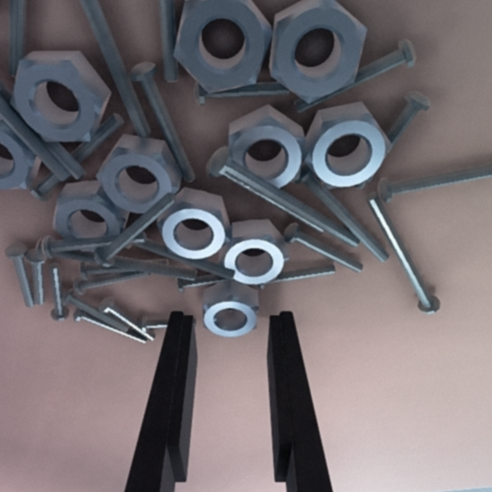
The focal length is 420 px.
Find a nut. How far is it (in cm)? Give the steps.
Location: (212, 296)
Endpoints: (202, 308), (258, 308)
Size in the image = 258 - 202 = 56 px
True size ≈ 1.8 cm
Distance from the camera = focal length * true size / size in the image = 420 * 1.8 / 56 = 13.5 cm
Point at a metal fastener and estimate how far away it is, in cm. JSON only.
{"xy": [356, 228], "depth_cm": 11.8}
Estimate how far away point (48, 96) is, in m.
0.10
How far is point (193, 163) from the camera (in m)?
0.11
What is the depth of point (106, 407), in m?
0.18
